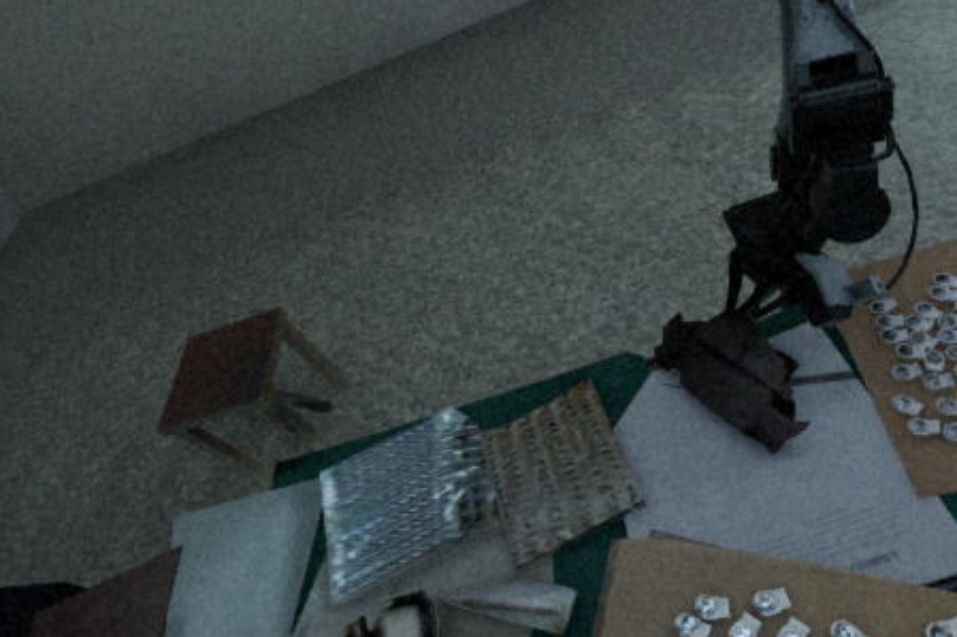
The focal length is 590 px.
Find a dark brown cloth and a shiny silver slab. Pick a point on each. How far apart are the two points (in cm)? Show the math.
Dark brown cloth: pixel (738, 376), depth: about 69.5 cm
Shiny silver slab: pixel (446, 497), depth: about 78.7 cm
Offset across the image: about 39.5 cm
Depth offset = 78.7 - 69.5 = 9.2 cm
Distance = sqrt(offset across the image^2 + depth offset^2) = sqrt(39.5^2 + 9.2^2) = 40.6 cm
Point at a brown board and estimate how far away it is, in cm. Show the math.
Position in the image: (555, 461)
Edges: (499, 498), (617, 443)
Span in the image = sqrt((617 - 499)^2 + (498 - 443)^2) = 130 px
Physical span: about 17.0 cm
Depth = focal length * physical span / span in the image = 590 * 17.0 / 130 = 77.2 cm
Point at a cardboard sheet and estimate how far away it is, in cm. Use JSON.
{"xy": [672, 574], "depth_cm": 55.9}
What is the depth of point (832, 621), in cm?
50.2
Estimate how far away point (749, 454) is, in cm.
70.0
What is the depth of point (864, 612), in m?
0.499
